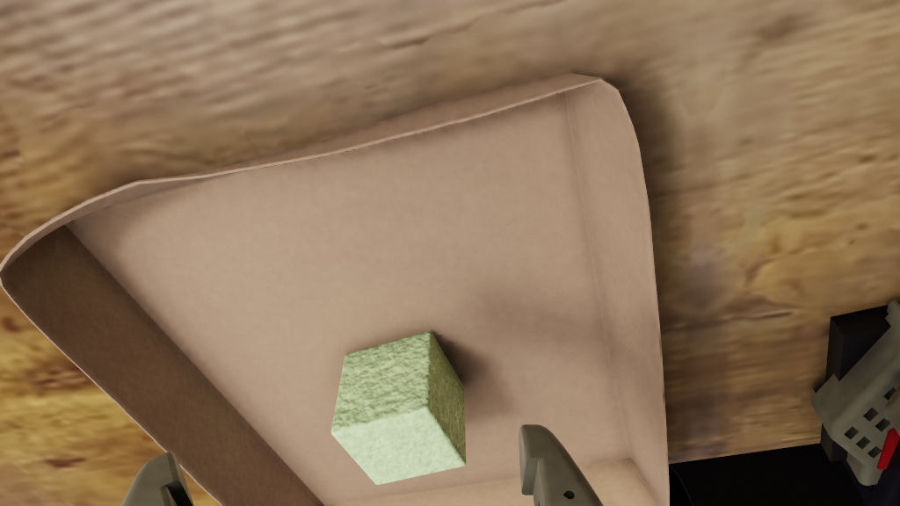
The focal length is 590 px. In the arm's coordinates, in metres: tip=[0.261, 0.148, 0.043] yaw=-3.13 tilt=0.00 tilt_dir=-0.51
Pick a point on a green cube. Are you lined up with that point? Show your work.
Green cube: pixel (395, 392)
Where the gripper would land: (440, 196)
Error right in the picture ≈ -0.014 m
Error up in the picture ≈ -0.059 m
Picture right, in the arm's axes = (cos(yaw), sin(yaw)) = (cos(-3.13), sin(-3.13)) = (-1.000, -0.012)
Picture up, in the arm's axes = (-sin(yaw), cos(yaw)) = (0.012, -1.000)
Move = error right * picture right + error up * picture up = -0.014 * (-1.000, -0.012) + (-0.059) * (0.012, -1.000) = (0.013, 0.059) m
Goal = tip + move = (0.261, 0.148) + (0.013, 0.059) = (0.274, 0.207) m
Distance to move = sqrt(0.013^2 + 0.059^2) = 0.060 m
Lined up (within 0.02 m)? 0.060 >= 0.02, so no
